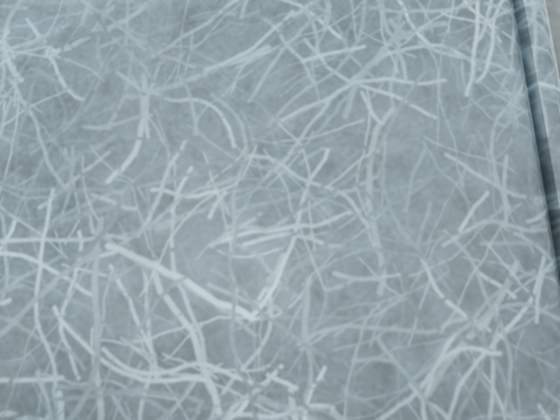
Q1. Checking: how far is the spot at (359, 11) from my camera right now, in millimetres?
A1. ~74 mm.

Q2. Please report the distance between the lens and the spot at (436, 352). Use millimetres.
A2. ~64 mm.

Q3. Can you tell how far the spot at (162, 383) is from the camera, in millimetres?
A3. ~64 mm.

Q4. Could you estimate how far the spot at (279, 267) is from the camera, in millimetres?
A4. ~67 mm.

